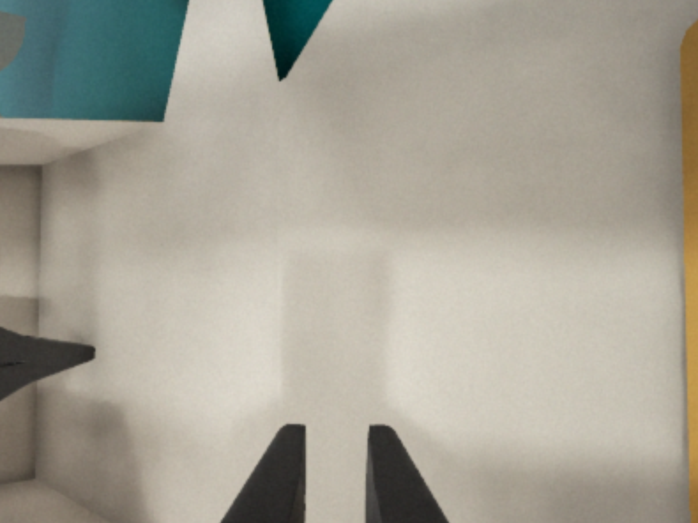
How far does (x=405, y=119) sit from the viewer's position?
0.18 m

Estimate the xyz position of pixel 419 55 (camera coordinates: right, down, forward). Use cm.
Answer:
(1.7, -4.9, 18.3)

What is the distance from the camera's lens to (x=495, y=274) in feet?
0.56

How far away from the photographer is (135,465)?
268 millimetres

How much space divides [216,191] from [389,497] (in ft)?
0.52

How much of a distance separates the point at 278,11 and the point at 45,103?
0.18 meters

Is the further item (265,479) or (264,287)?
(264,287)

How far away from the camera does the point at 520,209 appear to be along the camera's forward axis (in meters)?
0.17

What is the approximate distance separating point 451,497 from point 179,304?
0.11 meters

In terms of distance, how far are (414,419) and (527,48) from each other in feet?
0.29

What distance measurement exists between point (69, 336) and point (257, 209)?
0.14 meters

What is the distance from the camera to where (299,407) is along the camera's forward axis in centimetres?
20.0

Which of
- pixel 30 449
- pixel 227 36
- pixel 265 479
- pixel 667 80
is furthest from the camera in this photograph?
pixel 30 449

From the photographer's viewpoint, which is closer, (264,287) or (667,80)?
(667,80)

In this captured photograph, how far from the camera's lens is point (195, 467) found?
0.24 m

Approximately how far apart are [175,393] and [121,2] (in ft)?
0.49

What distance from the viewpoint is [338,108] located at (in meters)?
0.20

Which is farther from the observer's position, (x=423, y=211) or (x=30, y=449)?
(x=30, y=449)

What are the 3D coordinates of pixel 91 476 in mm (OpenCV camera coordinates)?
(-98, 82, 297)

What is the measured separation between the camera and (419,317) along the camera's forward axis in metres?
0.18

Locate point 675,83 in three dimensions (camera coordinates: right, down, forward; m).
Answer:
(0.064, -0.035, 0.153)

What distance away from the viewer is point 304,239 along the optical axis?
20.0 centimetres

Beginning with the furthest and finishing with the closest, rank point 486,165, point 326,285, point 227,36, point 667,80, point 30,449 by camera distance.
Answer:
1. point 30,449
2. point 227,36
3. point 326,285
4. point 486,165
5. point 667,80
